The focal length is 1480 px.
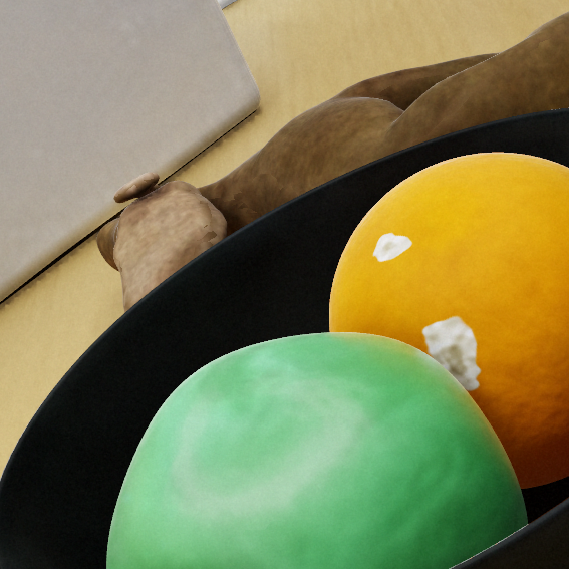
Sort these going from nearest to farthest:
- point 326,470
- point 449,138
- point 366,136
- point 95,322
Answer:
1. point 326,470
2. point 449,138
3. point 366,136
4. point 95,322

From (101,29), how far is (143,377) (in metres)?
0.29

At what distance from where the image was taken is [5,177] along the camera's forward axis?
602 mm

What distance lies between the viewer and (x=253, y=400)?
26.4 cm

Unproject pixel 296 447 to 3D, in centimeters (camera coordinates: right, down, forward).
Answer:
(0.2, 2.8, 25.5)

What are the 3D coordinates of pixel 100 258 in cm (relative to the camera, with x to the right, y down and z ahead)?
(-7.5, -1.1, 60.7)

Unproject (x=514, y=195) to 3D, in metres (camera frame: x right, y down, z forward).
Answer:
(0.047, -0.018, 0.298)

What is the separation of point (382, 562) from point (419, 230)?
77mm

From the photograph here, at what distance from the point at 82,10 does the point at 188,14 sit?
5.0cm

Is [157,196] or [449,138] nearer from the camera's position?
[449,138]

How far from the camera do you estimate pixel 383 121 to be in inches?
17.07

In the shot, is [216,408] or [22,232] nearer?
[216,408]

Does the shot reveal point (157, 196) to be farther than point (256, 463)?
Yes

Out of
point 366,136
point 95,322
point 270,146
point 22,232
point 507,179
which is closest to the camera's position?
point 507,179

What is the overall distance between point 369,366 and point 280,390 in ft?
0.06

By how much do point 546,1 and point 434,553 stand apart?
16.05 inches

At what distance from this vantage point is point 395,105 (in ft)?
1.52

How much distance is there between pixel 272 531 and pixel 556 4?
1.340 feet

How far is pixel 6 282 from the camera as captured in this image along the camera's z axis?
0.61m

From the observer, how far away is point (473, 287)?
289 millimetres

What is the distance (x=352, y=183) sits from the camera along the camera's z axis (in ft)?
1.22

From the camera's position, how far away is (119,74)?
625mm

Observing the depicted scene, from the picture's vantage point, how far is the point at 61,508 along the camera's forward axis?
0.33 m
